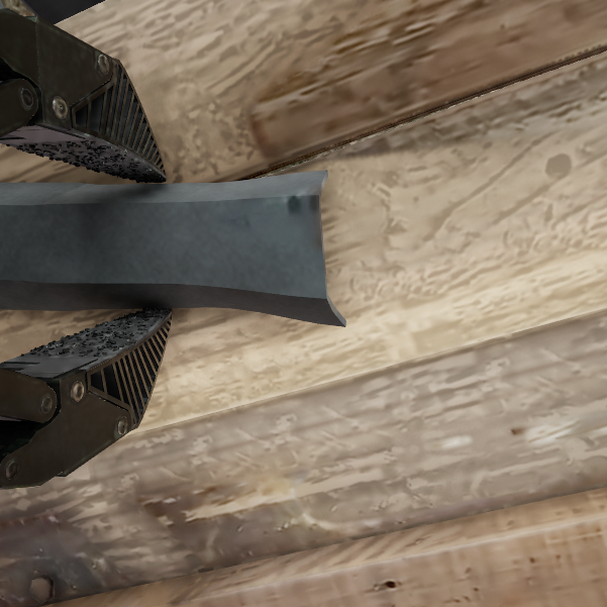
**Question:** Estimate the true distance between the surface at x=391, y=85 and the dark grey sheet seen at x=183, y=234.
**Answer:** 8.9 cm.

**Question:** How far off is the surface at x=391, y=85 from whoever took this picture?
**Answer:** 17.8 cm.

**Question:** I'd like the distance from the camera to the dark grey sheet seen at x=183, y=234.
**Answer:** 16.9 cm.

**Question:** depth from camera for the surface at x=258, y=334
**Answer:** 20.8 cm.

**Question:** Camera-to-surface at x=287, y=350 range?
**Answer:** 20.8 cm.

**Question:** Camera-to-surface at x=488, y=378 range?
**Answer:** 20.1 cm.

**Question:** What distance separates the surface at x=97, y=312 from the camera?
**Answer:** 21.7 cm.

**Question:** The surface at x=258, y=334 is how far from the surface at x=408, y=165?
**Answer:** 8.7 cm.

